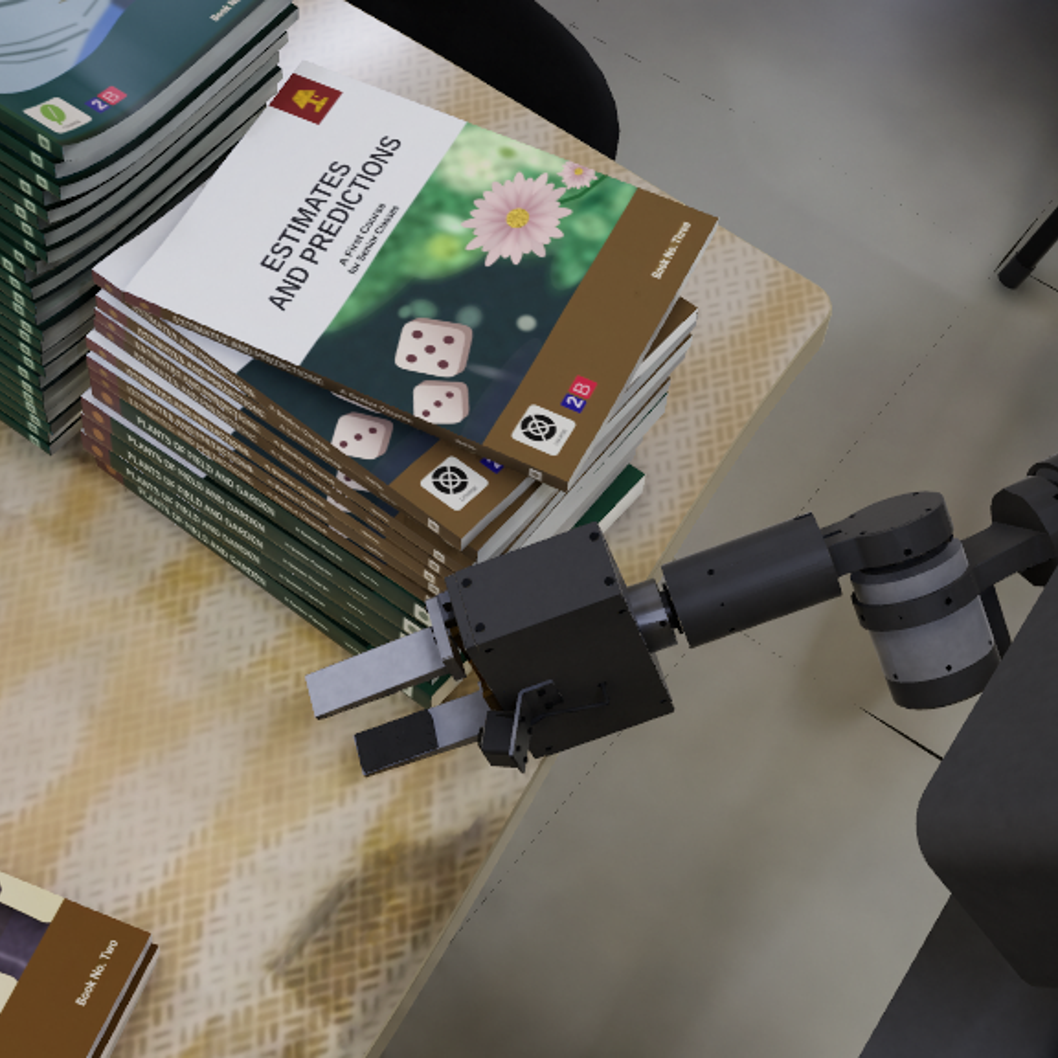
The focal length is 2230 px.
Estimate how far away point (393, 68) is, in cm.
160.3
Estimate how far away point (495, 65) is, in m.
1.707
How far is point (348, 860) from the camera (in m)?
1.255
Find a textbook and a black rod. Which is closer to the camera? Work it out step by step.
Textbook: at (291, 259), depth ≈ 125.6 cm
Black rod: at (1051, 232), depth ≈ 241.9 cm
Comparison: 125.6 < 241.9
Answer: textbook
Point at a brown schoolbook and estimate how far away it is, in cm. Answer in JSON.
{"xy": [254, 450], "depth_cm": 124.9}
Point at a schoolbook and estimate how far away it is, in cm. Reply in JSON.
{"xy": [320, 562], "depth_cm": 127.8}
